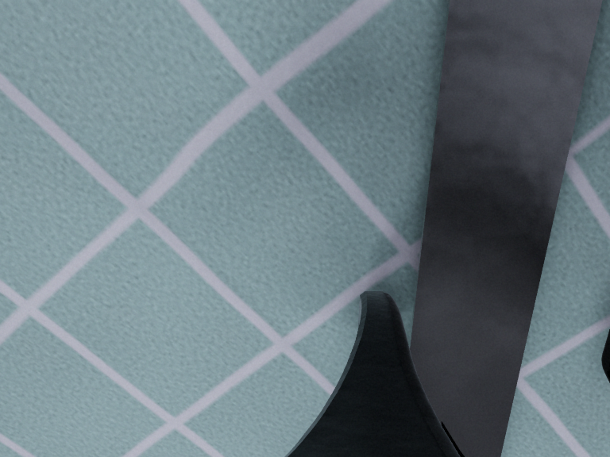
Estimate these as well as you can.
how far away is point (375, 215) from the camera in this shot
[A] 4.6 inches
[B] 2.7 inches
A
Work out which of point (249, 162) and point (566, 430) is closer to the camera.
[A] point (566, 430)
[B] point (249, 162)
B
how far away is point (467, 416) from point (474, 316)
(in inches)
1.2 inches
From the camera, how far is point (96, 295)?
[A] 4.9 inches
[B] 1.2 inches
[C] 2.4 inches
A
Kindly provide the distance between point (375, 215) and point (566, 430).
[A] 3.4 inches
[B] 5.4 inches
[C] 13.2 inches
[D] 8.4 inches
A
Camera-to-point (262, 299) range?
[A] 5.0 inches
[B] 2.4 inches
A
